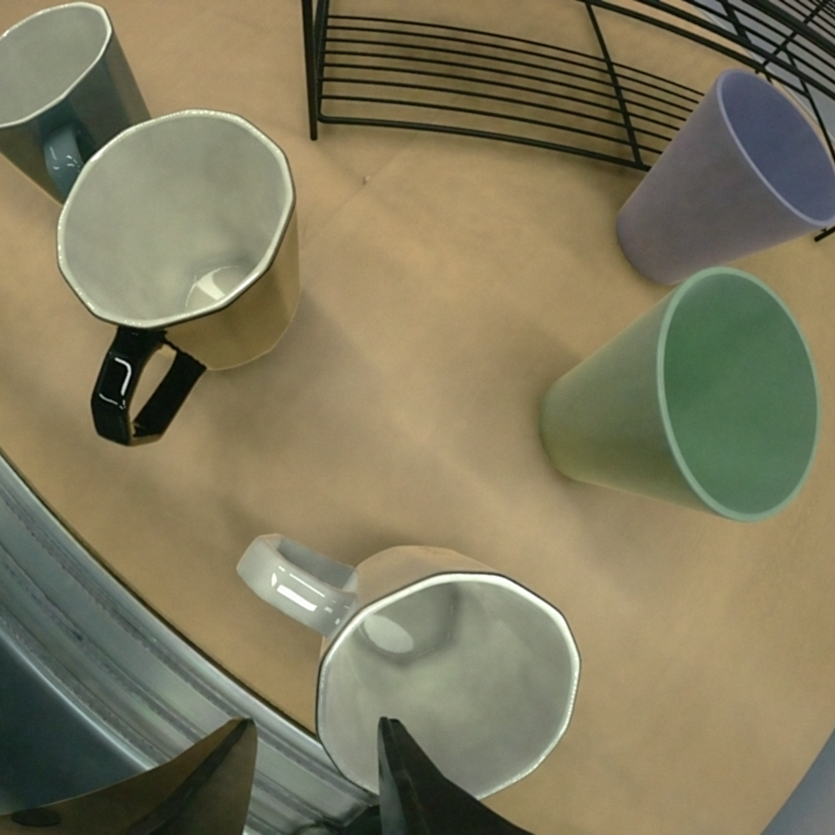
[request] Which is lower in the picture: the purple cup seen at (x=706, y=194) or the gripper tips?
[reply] The gripper tips.
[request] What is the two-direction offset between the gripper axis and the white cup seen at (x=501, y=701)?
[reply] 6.7 cm to the right, then 6.4 cm down.
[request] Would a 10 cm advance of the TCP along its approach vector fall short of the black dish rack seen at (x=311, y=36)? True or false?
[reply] True.
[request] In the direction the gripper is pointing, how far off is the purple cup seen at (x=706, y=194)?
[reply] 13.8 cm.
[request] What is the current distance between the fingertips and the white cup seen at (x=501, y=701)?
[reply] 10.2 cm.
